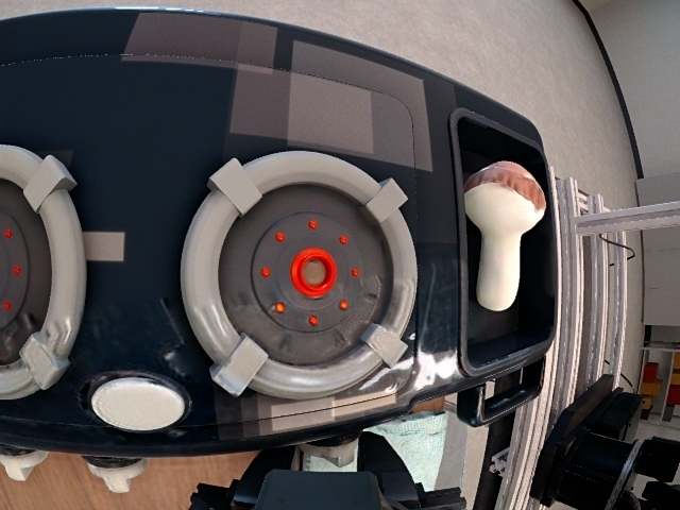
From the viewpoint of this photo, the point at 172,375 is 8.2 cm away.
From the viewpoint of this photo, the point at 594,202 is 34.1 cm away.
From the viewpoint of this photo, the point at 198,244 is 8.1 cm away.
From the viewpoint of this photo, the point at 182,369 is 8.3 cm away.
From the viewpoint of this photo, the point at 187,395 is 8.3 cm away.
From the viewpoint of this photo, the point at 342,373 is 9.8 cm away.
